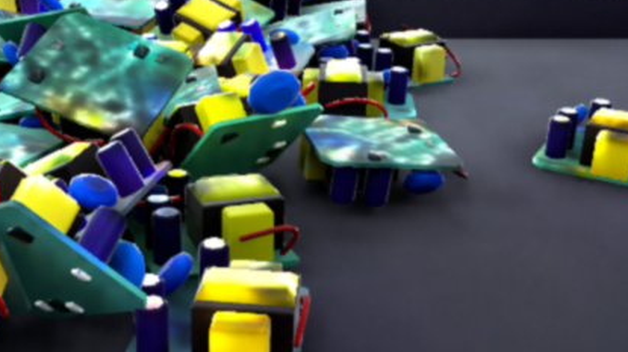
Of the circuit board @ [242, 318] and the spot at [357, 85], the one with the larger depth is the spot at [357, 85].
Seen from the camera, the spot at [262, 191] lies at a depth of 21 centimetres.
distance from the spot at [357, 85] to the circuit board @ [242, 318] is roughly 14 centimetres
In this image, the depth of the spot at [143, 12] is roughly 36 centimetres.
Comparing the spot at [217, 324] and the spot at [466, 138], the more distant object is the spot at [466, 138].
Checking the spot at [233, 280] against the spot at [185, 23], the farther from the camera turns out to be the spot at [185, 23].
